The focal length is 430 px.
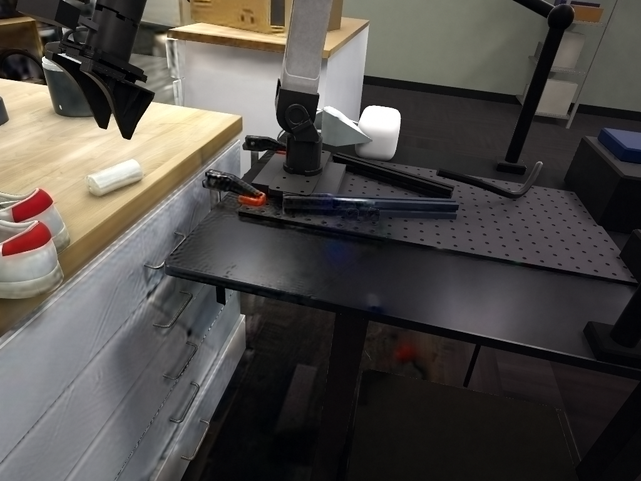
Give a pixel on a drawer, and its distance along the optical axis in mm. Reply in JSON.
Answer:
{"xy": [180, 440], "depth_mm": 994}

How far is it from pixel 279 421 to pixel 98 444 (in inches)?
27.59

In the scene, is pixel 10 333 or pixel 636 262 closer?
pixel 10 333

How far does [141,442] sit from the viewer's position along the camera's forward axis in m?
0.830

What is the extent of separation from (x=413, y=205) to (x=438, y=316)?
22.7cm

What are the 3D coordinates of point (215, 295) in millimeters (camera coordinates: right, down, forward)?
(-265, 139, 1077)

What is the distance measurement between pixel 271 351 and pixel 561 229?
1092 mm

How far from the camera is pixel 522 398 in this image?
1466 millimetres

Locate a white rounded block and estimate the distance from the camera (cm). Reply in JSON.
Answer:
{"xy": [384, 129], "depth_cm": 86.7}

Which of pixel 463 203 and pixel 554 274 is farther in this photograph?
pixel 463 203

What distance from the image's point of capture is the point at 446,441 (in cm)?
108.5

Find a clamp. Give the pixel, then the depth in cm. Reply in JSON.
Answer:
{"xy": [255, 196], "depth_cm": 69.1}

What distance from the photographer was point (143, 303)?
2.432ft

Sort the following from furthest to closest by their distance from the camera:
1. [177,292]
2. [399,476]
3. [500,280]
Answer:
[399,476]
[177,292]
[500,280]

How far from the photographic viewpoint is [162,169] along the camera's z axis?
74.6 centimetres

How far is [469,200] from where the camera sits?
2.556 feet

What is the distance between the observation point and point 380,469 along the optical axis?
1009 millimetres

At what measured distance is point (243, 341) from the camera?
1.366 meters

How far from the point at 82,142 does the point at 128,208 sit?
271mm

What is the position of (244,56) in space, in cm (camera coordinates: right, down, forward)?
(-39.6, -96.0, 223.3)
